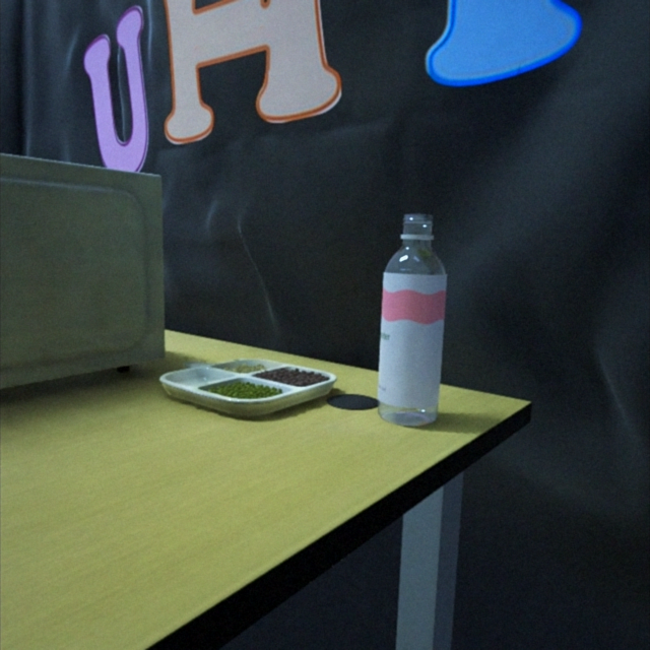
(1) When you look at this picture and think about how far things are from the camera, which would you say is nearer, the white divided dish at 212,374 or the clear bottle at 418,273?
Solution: The clear bottle
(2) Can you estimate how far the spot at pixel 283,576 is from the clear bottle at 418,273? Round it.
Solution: 0.30 m
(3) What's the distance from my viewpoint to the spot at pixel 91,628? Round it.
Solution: 0.23 m
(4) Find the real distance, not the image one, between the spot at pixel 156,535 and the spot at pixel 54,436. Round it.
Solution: 0.21 m
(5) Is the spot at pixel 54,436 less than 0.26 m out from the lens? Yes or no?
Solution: No
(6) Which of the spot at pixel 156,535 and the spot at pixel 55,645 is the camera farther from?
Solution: The spot at pixel 156,535
